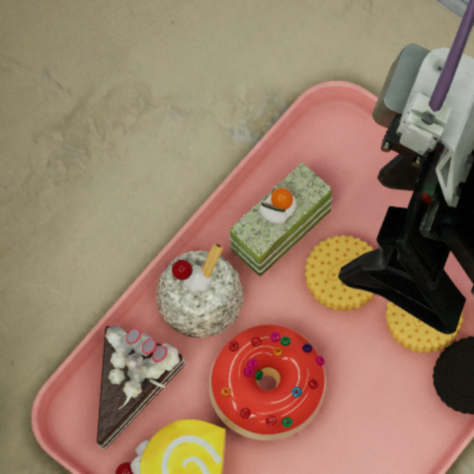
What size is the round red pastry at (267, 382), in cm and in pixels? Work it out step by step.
Physical span ≈ 7.0 cm
Endpoints: (267, 323), (267, 440)
Apparent span = 440 − 323 = 117 px
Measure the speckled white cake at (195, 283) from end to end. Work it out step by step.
Physical span ≈ 5.3 cm
Endpoints: (185, 252), (213, 335)
Apparent span = √((213 − 185)² + (335 − 252)²) = 88 px
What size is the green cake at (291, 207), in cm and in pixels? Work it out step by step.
Physical span ≈ 7.0 cm
Endpoints: (240, 258), (321, 179)
Apparent span = √((321 − 240)² + (258 − 179)²) = 113 px
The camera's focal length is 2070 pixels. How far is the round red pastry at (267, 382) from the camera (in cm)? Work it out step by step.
Depth = focal length × physical span ÷ apparent span = 2070 × 7.0 ÷ 117 = 123.8 cm
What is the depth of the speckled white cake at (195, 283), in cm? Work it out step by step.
Depth = focal length × physical span ÷ apparent span = 2070 × 5.3 ÷ 88 = 124.7 cm
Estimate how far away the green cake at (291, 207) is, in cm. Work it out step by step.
Depth = focal length × physical span ÷ apparent span = 2070 × 7.0 ÷ 113 = 128.2 cm
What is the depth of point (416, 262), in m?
1.087
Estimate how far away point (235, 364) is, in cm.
122.4
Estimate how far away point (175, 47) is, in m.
1.338
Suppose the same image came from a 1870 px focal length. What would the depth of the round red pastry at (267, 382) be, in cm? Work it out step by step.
Depth = focal length × physical span ÷ apparent span = 1870 × 7.0 ÷ 117 = 111.9 cm
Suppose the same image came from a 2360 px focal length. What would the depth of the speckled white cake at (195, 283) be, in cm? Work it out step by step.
Depth = focal length × physical span ÷ apparent span = 2360 × 5.3 ÷ 88 = 142.1 cm
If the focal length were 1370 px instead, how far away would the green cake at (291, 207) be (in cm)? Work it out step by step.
Depth = focal length × physical span ÷ apparent span = 1370 × 7.0 ÷ 113 = 84.9 cm
